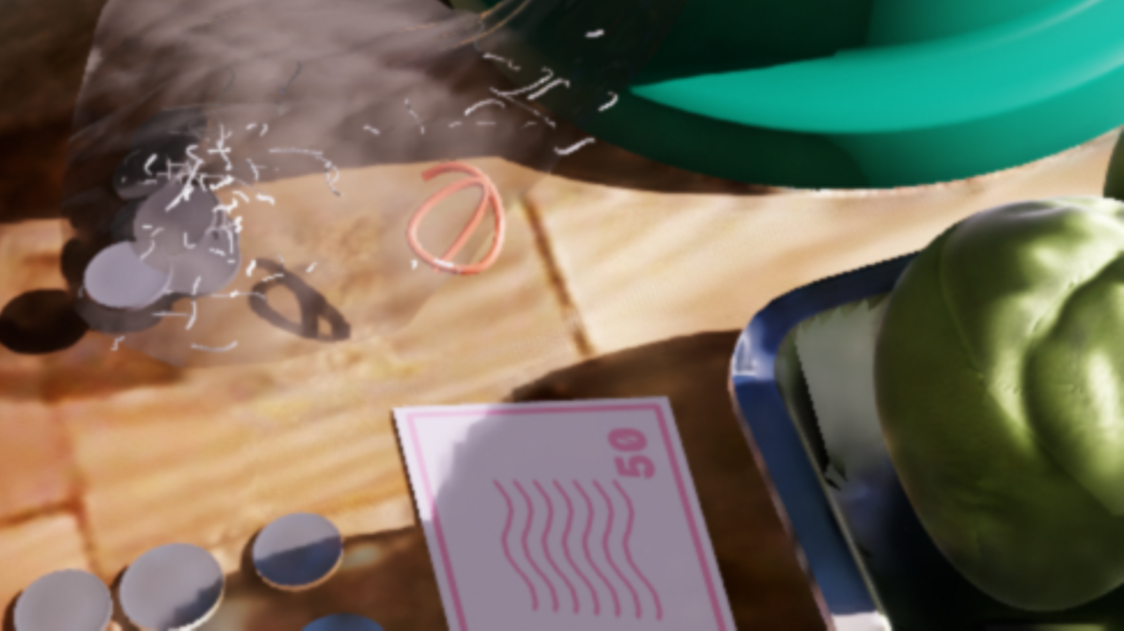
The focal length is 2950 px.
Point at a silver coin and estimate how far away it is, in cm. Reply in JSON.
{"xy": [166, 597], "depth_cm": 73.8}
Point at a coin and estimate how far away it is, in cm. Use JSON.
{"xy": [284, 565], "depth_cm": 74.0}
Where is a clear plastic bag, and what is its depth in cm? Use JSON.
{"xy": [199, 169], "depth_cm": 80.6}
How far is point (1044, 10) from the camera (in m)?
0.80
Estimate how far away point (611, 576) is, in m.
0.72
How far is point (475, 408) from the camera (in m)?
0.77
